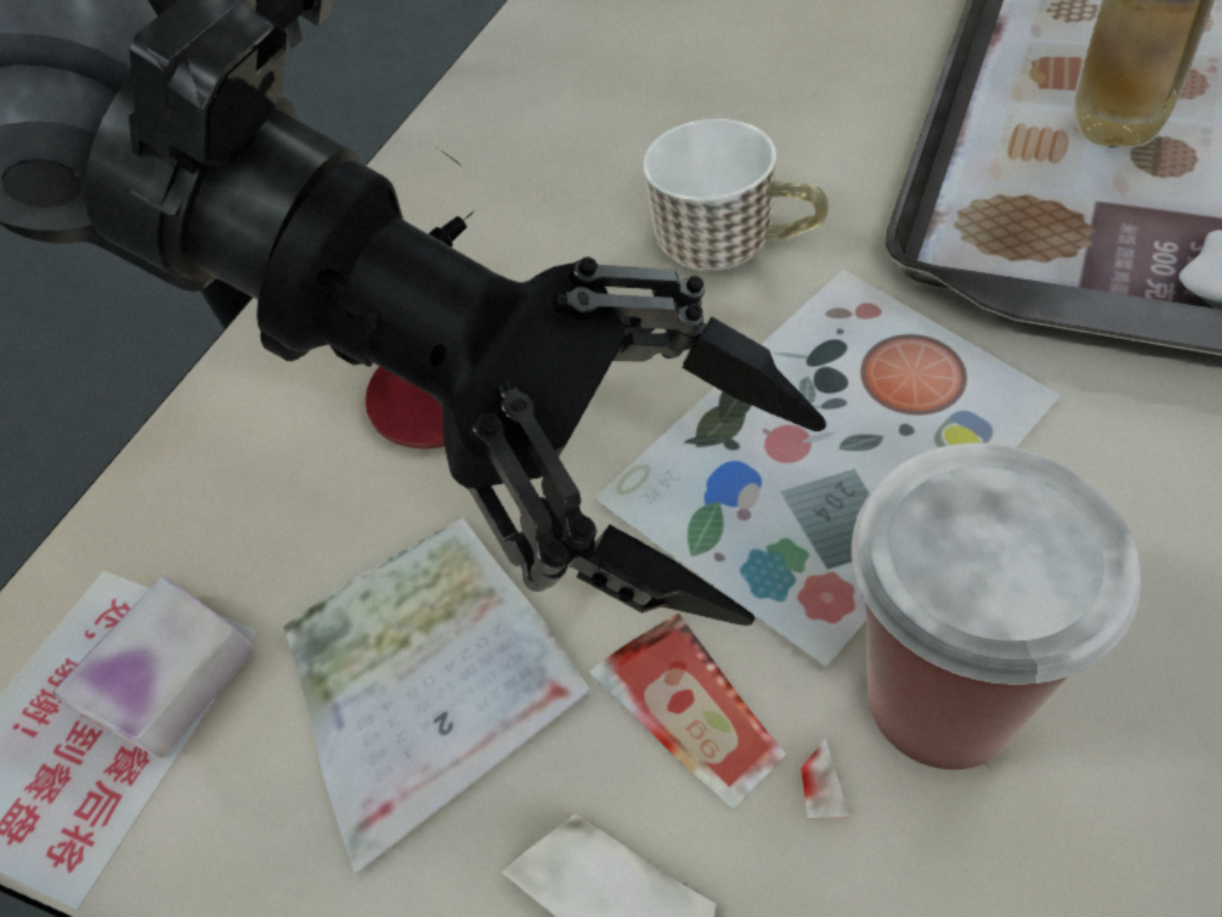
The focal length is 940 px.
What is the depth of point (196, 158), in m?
0.280
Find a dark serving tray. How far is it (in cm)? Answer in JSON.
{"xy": [940, 128], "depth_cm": 64.0}
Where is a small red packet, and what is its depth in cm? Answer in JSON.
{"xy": [692, 681], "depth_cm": 42.1}
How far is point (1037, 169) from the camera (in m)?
0.603
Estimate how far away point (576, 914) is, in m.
0.367
